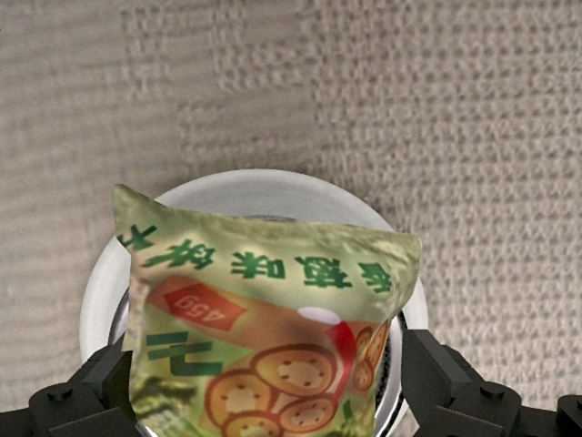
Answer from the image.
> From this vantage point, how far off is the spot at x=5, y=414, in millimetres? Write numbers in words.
One hundred one millimetres.
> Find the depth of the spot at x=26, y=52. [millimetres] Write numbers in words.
Two hundred twenty-eight millimetres.
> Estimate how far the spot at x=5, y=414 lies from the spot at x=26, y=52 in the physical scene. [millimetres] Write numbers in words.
One hundred ninety-one millimetres.
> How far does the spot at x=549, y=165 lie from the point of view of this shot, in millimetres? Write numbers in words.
Two hundred forty-five millimetres.
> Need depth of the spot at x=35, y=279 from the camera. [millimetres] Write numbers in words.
Two hundred forty-three millimetres.
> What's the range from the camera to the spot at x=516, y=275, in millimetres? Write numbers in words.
Two hundred fifty-three millimetres.
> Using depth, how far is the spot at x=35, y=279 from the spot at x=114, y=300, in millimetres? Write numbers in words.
Forty-seven millimetres.
